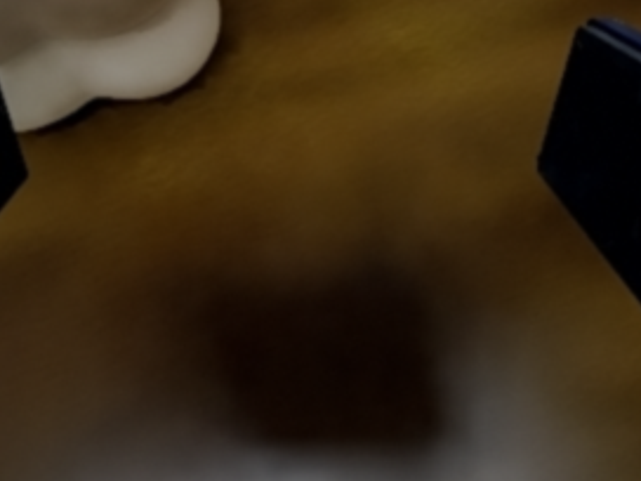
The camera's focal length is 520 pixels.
[request] What distance is the spot at [630, 142] from the camera at? I need it in mm. Reply in plain English.
[reply] About 67 mm from the camera.
[request] The spot at [401, 321] and the spot at [630, 142]: distance? I need it in mm. Reply in plain English.
[reply] It comes to 107 mm.
[request] How far does the spot at [93, 213] lie from the point of view of this shot? I need it in mm. Reply in plain English.
[reply] Its depth is about 171 mm.
[request] For this image, determine the depth of the spot at [630, 279]. I need it in mm. Reply in plain English.
[reply] The spot at [630, 279] sits about 68 mm away.
[request] Taking depth into account, what's the distance between the spot at [137, 119] and the spot at [630, 279]? I need it in mm. Reply in plain English.
[reply] Straight line: 157 mm.
[request] If I'm looking through this camera, how far away is the spot at [536, 241]? I need it in mm. Reply in plain English.
[reply] Roughly 172 mm.
[request] I'd like to know the distance between the spot at [536, 241] and the spot at [93, 213]. I need it in mm. Reply in plain English.
[reply] I get 146 mm.
